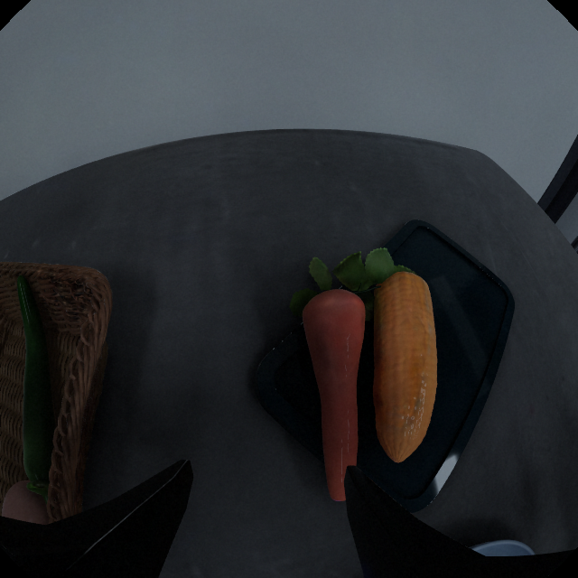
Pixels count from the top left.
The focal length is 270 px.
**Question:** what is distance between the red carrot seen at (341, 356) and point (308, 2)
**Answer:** roughly 47.3cm

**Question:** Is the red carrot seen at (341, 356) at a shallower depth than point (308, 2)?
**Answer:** yes

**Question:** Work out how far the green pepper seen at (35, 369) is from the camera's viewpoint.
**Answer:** It's 12.3cm away.

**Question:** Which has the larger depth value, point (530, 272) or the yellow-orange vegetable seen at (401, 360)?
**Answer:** Looks like point (530, 272).

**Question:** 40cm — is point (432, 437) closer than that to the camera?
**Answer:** yes

